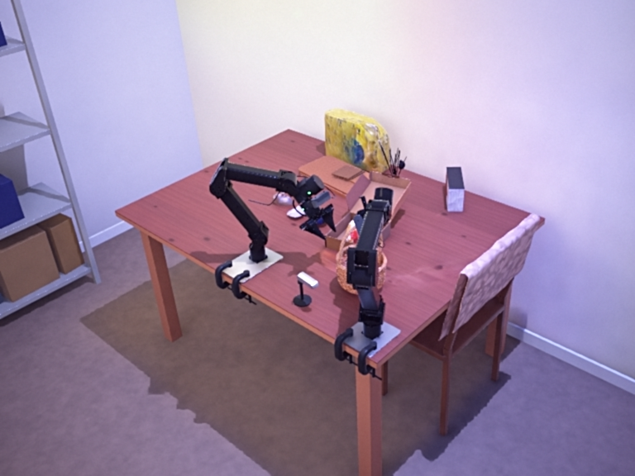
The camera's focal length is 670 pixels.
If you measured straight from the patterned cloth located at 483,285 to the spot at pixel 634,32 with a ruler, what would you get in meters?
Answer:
1.00m
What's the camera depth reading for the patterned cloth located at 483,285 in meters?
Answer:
2.36m
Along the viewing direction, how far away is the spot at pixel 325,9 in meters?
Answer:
3.18m
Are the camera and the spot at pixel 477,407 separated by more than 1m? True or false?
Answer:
true
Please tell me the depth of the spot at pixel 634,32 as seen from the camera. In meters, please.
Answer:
2.27m
